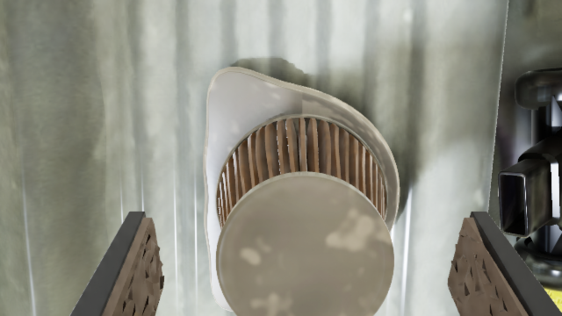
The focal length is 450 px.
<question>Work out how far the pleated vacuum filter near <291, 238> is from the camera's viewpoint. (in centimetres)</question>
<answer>It's roughly 12.1 cm from the lens.</answer>
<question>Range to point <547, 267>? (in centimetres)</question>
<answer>I'd say 27.5 cm.</answer>
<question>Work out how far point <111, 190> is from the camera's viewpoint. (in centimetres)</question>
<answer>The camera is 21.4 cm from point <111, 190>.</answer>
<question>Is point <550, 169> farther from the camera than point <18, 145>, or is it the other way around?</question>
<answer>Probably point <550, 169>.</answer>
